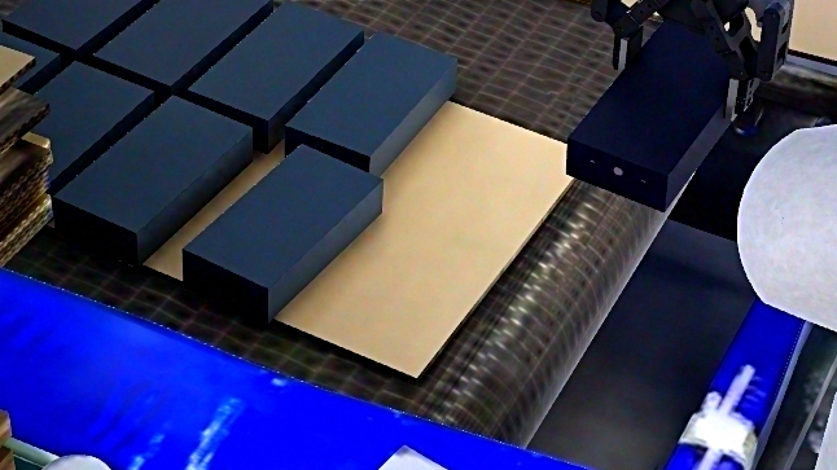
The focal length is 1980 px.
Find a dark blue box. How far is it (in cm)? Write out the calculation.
Location: (645, 117)
Edges: (610, 84), (706, 156)
Apparent size = sqrt((706 - 610)**2 + (156 - 84)**2) = 120 px
Actual size ~ 8.4 cm
Depth = focal length * actual size / apparent size = 1980 * 8.4 / 120 = 138.6 cm
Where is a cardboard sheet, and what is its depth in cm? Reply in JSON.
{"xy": [430, 203], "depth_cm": 155.7}
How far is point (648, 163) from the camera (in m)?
1.326
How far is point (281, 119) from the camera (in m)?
1.585
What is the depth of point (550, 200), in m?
1.573
